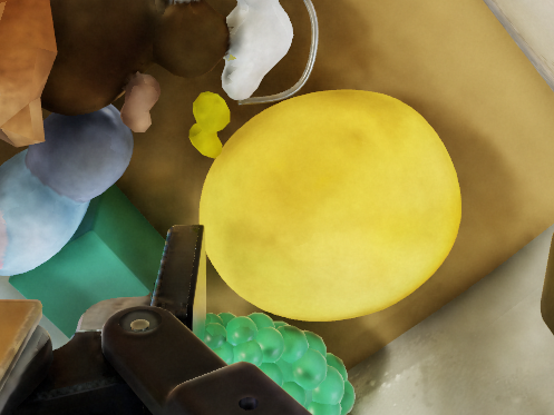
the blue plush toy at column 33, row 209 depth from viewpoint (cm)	18
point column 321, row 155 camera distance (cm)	17
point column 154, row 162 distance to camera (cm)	22
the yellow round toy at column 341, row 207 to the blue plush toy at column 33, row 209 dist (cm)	7
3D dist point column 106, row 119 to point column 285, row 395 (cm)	10
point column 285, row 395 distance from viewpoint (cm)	9
